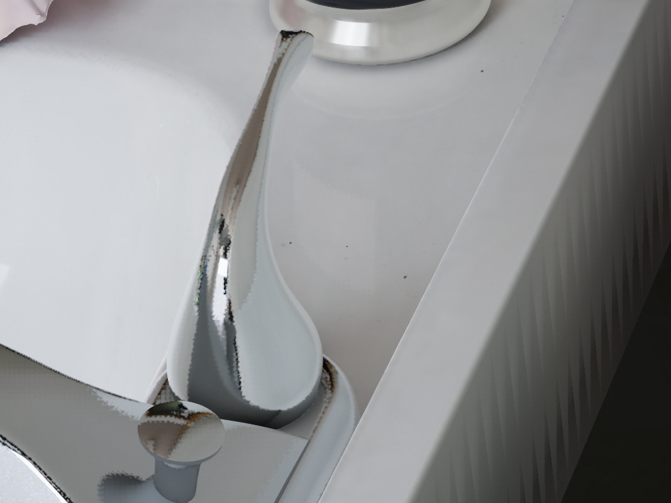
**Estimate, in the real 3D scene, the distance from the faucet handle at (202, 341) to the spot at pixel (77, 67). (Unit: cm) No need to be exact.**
20

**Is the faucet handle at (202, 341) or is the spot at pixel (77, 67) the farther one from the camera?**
spot at pixel (77, 67)

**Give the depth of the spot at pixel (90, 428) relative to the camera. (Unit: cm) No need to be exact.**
70

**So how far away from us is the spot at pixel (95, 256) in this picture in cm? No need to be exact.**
91

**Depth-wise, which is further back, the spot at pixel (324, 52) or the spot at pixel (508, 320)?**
spot at pixel (324, 52)

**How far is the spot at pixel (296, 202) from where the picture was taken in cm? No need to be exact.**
84

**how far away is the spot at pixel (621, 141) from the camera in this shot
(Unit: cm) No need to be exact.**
78

